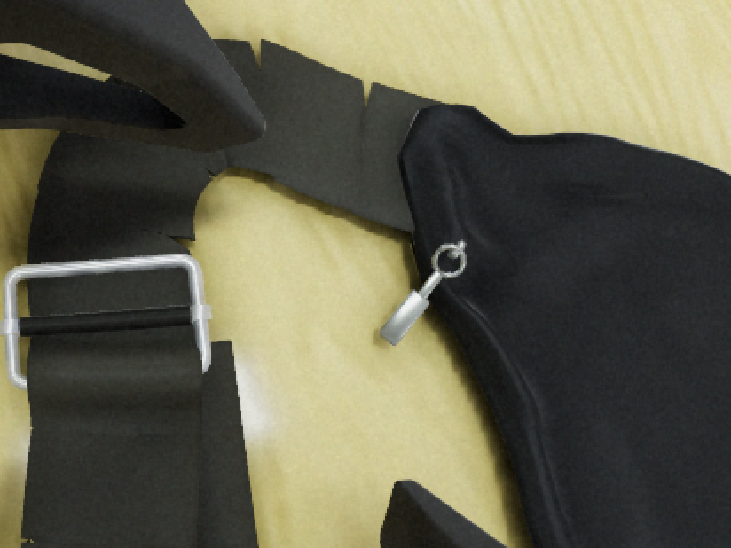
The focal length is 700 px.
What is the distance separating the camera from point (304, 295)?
16.6cm

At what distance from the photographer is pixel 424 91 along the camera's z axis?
191mm

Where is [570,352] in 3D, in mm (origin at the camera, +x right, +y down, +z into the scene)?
(52, 20, 174)

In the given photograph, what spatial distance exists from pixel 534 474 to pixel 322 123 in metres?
0.099

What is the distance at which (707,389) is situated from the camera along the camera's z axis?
7.24 inches

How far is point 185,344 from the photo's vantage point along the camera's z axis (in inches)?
5.76

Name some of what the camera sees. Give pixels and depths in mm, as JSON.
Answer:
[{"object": "silver sliding buckle", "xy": [192, 313], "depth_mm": 148}, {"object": "black bag strap", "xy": [119, 527], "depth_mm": 134}]

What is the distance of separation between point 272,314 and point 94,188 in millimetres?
51

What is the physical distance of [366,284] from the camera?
0.171 metres

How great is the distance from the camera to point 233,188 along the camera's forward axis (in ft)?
0.548

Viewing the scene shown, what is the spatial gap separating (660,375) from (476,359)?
59 mm

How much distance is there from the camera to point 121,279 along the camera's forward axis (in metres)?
0.148

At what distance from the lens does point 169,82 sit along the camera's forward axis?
0.304ft

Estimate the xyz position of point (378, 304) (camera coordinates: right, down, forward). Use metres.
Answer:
(0.003, 0.007, 0.171)

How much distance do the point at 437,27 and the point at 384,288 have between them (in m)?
0.081
